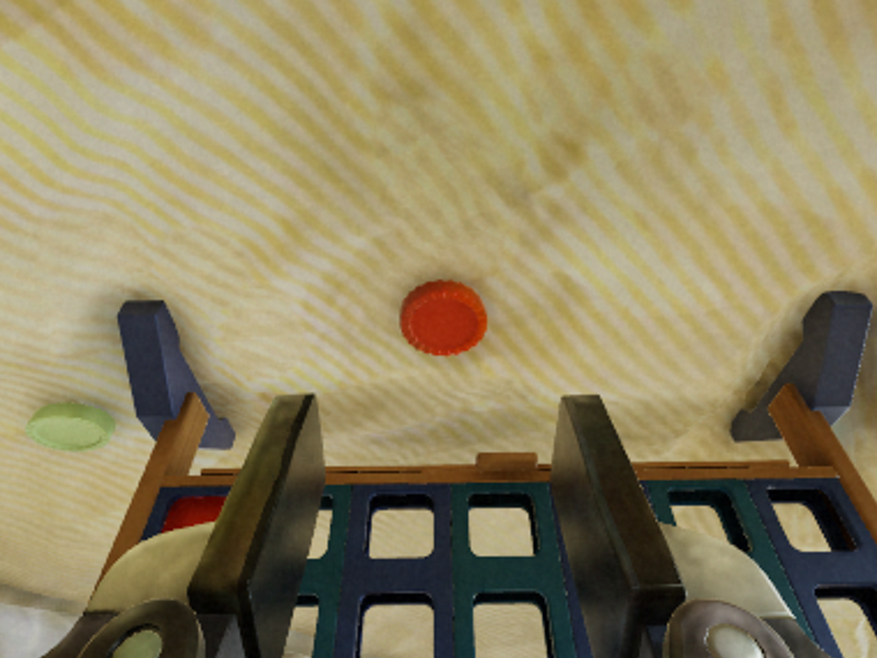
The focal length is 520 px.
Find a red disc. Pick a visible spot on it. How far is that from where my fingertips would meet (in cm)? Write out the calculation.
Where the fingertips would meet: pixel (437, 435), depth ≈ 9.8 cm
Red disc: pixel (432, 312), depth ≈ 19.0 cm
Forward = object depth − fingertip depth = 19.0 − 9.8 = 9.2 cm
Right of the fingertips ≈ -0.2 cm
Down from the fingertips ≈ -1.8 cm
Total distance = √(forward² + right² + down²) = √(9.2² + (-0.2)² + (-1.8)²) = 9.4 cm
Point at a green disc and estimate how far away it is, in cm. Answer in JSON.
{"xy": [63, 416], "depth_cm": 21.4}
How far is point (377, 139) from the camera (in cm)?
15.0
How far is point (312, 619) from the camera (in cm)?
42.9
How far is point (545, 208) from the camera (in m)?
0.165
